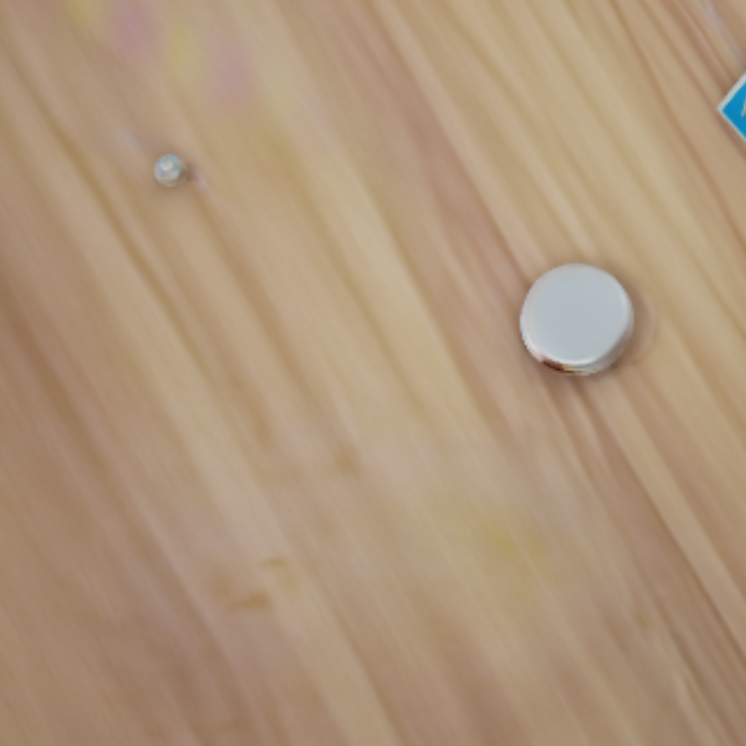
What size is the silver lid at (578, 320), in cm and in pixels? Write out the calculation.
True size ≈ 5.7 cm
Edges: (537, 279), (616, 358)
Size in the image = √((616 - 537)² + (358 - 279)²) = 112 px
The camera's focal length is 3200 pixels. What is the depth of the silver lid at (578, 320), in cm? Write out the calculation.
Distance = focal length × true size / size in the image = 3200 × 5.7 / 112 = 162.9 cm
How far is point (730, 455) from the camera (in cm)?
161.2
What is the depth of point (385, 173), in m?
1.67
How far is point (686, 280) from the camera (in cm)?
164.0
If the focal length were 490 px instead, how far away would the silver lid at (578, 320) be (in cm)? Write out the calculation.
Distance = focal length × true size / size in the image = 490 × 5.7 / 112 = 24.9 cm
